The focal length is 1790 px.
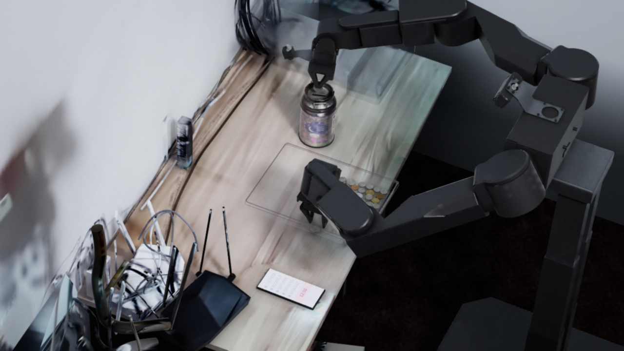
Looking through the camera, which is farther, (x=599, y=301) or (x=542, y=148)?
(x=599, y=301)

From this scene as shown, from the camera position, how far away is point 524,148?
4008mm

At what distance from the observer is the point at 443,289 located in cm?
537.8

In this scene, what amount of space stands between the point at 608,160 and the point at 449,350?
3.064 feet

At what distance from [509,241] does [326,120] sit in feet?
3.641

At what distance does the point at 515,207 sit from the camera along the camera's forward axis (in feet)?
12.997

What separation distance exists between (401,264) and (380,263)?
6.2cm

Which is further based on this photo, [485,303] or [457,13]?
[485,303]

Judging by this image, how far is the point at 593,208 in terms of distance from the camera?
4.255 meters

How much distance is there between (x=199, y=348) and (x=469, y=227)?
159.3 centimetres

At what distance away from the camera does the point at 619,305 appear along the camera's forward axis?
5.368 meters

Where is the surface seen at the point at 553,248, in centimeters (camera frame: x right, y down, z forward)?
(57.6, 17.5, 426.2)

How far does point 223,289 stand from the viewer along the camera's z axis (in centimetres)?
428.1

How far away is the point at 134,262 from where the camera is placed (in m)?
4.341

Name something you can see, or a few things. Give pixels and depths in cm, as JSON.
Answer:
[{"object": "phone", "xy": [271, 279], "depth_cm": 436.1}, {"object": "dark brown strip", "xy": [245, 95], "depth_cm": 482.3}, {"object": "coin can", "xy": [322, 122], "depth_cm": 465.3}, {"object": "black wifi router", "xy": [200, 314], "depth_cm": 422.2}, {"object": "dark curved rod", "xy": [100, 260], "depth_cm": 392.9}]

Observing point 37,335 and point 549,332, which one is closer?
point 37,335

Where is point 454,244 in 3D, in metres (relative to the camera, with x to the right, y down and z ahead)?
(0.440, 0.213, 5.516)

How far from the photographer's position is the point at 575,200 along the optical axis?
162.61 inches
